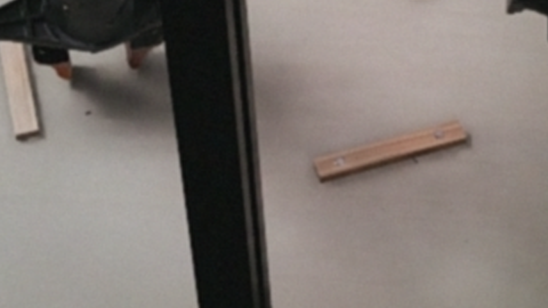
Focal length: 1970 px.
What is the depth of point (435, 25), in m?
1.489
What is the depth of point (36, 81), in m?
1.472
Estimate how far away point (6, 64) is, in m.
1.475
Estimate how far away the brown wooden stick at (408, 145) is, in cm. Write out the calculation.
Physical size: about 11.1 cm
Endpoints: (315, 171), (463, 131)
Size in pixels = sqrt((463 - 315)^2 + (171 - 131)^2) = 153 px
Distance from the camera = focal length * physical size / size in pixels = 1970 * 11.1 / 153 = 142.9 cm
